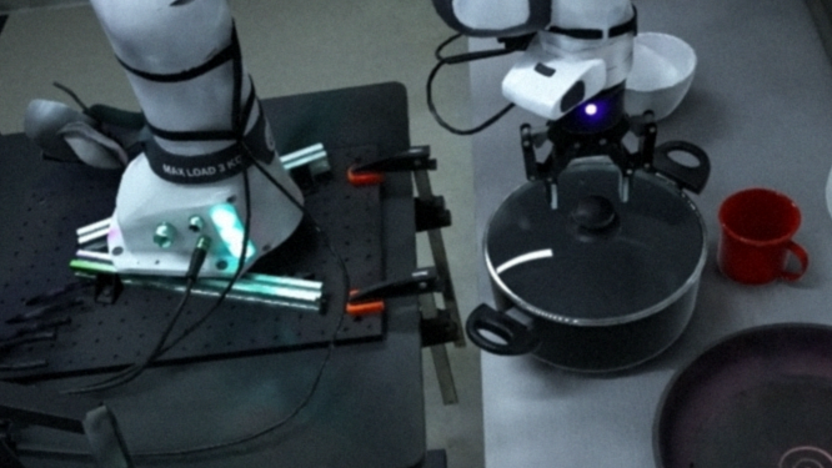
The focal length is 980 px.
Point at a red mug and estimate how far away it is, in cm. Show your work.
Location: (773, 225)
Edge pixels: (762, 188), (762, 284)
Apparent size = 284 − 188 = 96 px
Actual size ≈ 11.2 cm
Distance from the camera = focal length × actual size / apparent size = 980 × 11.2 / 96 = 114.3 cm
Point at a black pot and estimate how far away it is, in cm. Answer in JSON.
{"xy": [587, 346], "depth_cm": 106.5}
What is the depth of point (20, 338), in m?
1.07
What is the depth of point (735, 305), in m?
1.16
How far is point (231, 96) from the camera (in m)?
0.95
